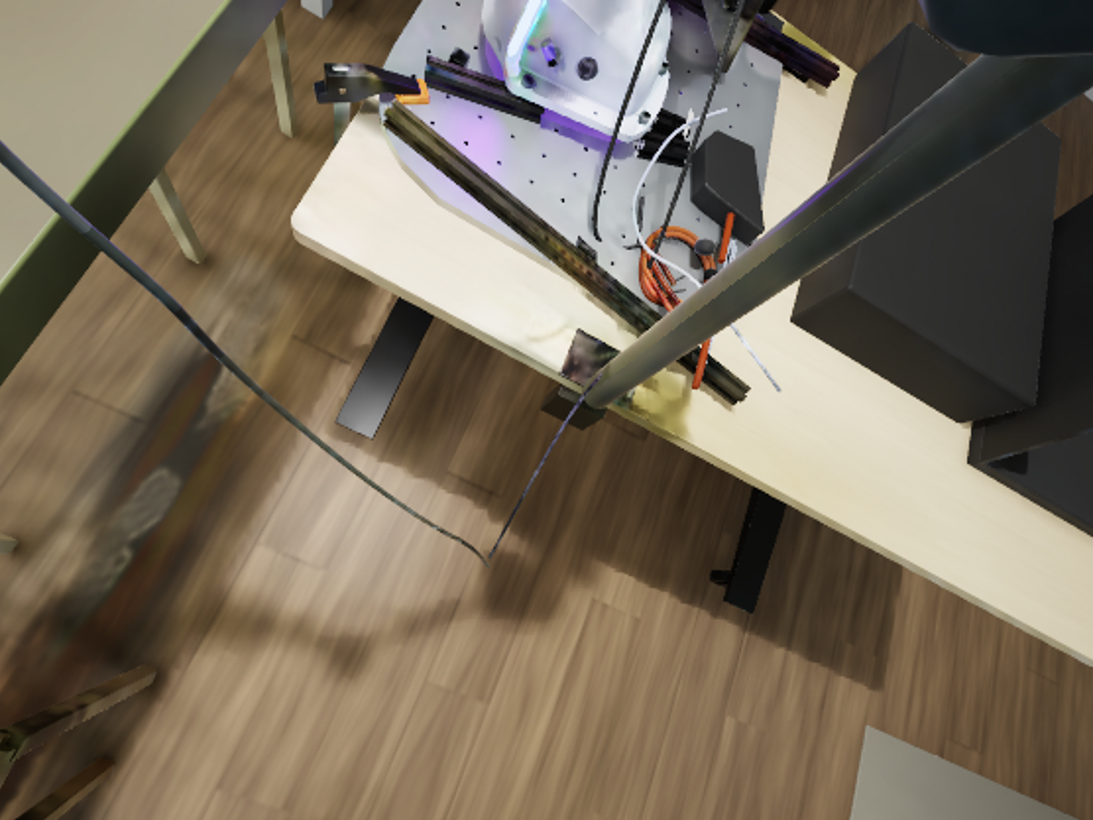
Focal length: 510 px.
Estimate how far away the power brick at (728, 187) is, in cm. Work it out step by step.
Actual size ≈ 8.4 cm
Edge pixels: (690, 193), (758, 184)
Apparent size = sqrt((758 - 690)^2 + (193 - 184)^2) = 69 px
Depth = focal length * actual size / apparent size = 510 * 8.4 / 69 = 62.1 cm
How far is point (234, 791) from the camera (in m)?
1.007
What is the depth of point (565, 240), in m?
0.542
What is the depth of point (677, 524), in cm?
139.9
